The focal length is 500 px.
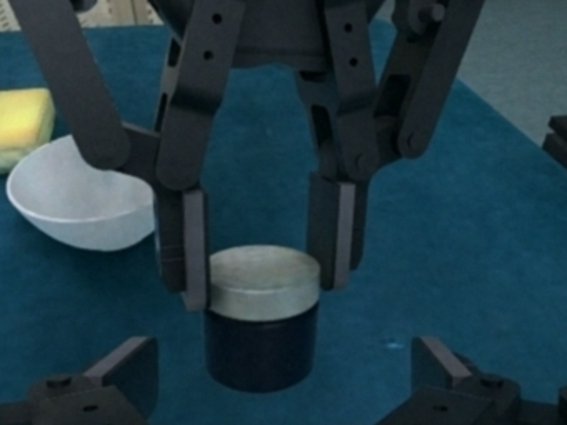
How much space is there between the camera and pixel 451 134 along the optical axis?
19.51 inches

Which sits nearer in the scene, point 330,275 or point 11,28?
point 330,275

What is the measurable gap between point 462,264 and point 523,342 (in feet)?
0.232

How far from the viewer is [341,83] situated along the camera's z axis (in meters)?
0.138

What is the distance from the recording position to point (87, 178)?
0.394 m

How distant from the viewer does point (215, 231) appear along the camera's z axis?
37.9cm

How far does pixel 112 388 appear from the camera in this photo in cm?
9.3

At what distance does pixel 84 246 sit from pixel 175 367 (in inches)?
4.18

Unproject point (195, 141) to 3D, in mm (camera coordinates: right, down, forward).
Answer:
(-23, -19, 134)

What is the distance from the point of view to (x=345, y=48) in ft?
0.444

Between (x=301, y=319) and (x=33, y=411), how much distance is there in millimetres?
80

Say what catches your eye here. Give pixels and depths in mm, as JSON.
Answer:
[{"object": "small jar", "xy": [231, 351], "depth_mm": 156}]

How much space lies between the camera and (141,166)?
136 millimetres

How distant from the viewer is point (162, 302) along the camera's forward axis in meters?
0.323

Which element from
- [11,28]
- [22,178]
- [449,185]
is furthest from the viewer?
[11,28]

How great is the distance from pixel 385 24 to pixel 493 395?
0.750 metres

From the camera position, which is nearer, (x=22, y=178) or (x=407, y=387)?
(x=407, y=387)

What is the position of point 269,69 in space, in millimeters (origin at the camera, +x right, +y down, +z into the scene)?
(-16, -177, 621)
